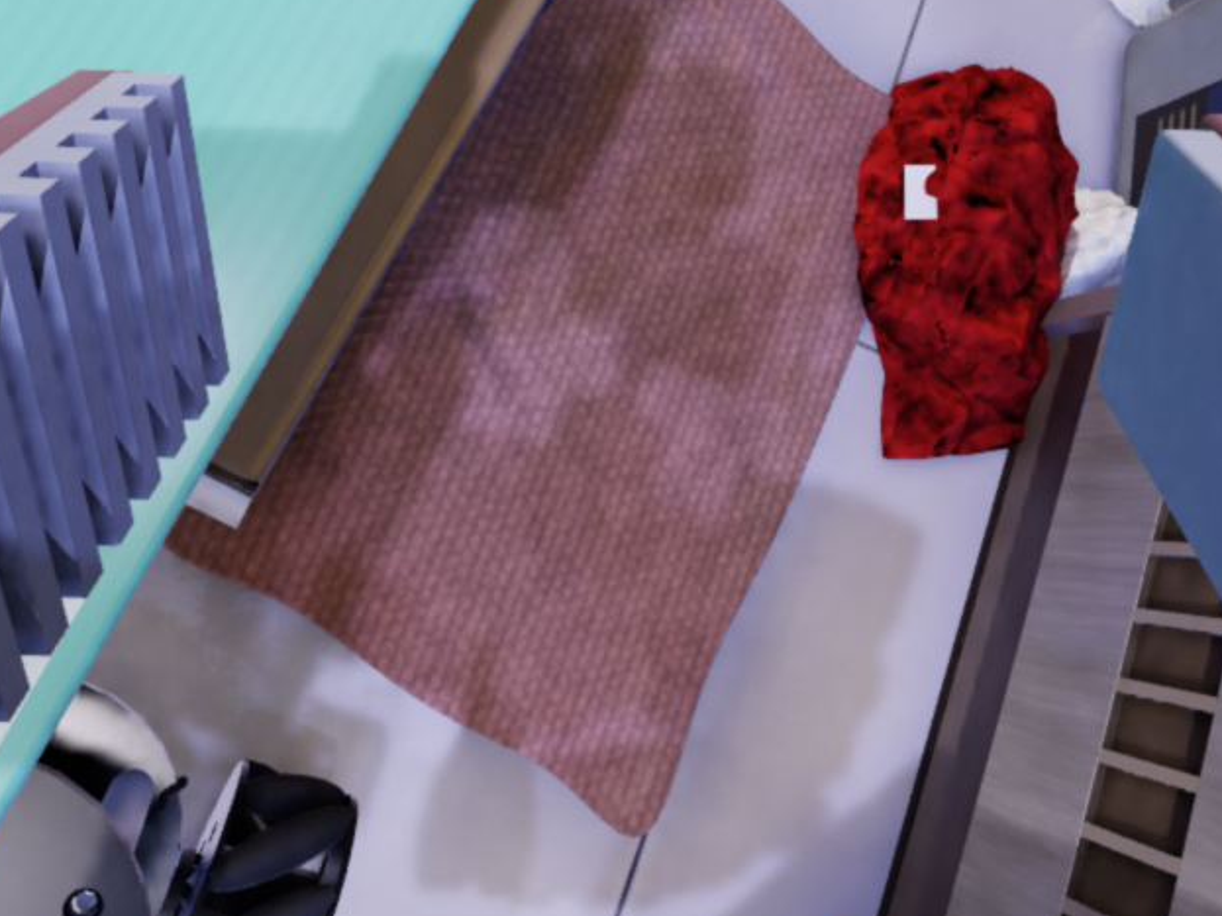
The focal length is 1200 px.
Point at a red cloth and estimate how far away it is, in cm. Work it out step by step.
Pixel: (942, 328)
Edge pixels: (965, 66), (965, 454)
Apparent size = 454 - 66 = 388 px
Actual size ~ 29.8 cm
Depth = focal length * actual size / apparent size = 1200 * 29.8 / 388 = 92.2 cm
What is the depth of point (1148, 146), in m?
0.931
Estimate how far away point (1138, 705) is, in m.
0.671
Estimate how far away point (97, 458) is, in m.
0.061
